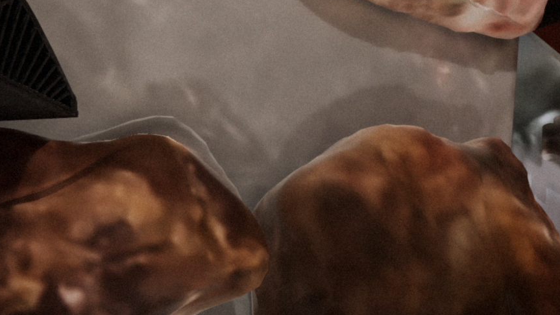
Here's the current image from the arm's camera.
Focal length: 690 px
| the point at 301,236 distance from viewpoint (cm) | 21.9 |
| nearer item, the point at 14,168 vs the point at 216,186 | point at 14,168 |
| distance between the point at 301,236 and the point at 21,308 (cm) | 8.8 |
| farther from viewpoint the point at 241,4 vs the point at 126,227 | point at 241,4 |
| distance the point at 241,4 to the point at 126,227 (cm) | 14.0 |
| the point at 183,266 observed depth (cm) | 18.4 |
